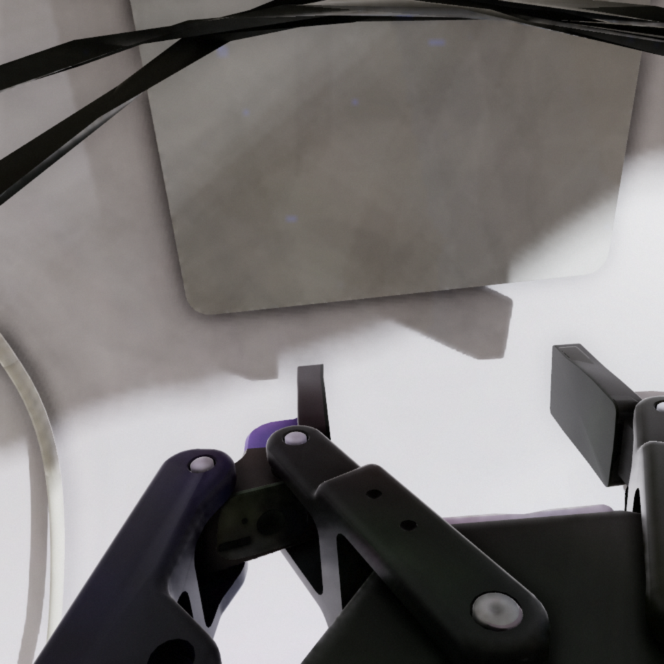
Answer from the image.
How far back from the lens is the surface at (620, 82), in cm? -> 14.5 cm
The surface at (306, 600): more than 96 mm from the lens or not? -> yes
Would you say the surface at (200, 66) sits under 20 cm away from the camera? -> yes
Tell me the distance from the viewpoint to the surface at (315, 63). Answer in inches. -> 5.3 in
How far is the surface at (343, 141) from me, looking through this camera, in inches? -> 5.7 in
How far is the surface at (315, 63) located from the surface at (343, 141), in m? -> 0.018 m
